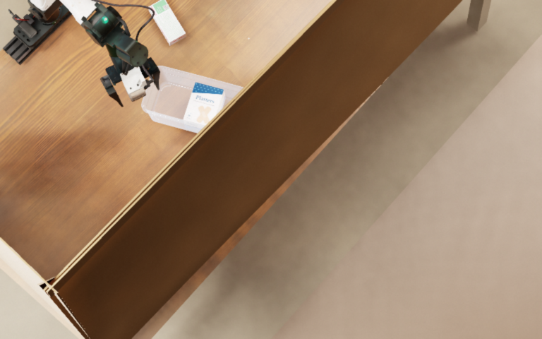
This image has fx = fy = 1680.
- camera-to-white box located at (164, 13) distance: 4.5m
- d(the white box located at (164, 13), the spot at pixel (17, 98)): 0.5m
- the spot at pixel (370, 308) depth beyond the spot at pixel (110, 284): 1.2m
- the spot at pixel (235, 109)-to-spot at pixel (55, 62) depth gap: 0.8m
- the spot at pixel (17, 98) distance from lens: 4.5m
